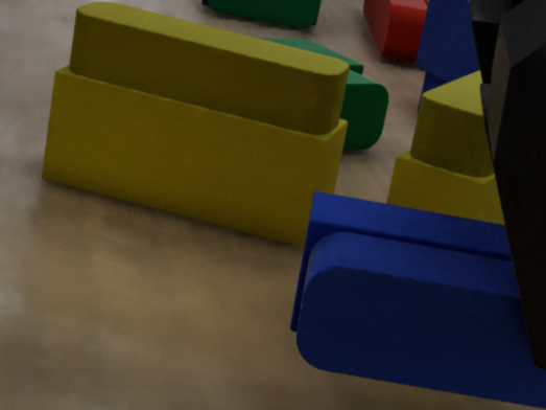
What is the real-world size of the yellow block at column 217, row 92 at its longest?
Roughly 9.8 cm
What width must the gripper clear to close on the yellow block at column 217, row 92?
Roughly 6.3 cm
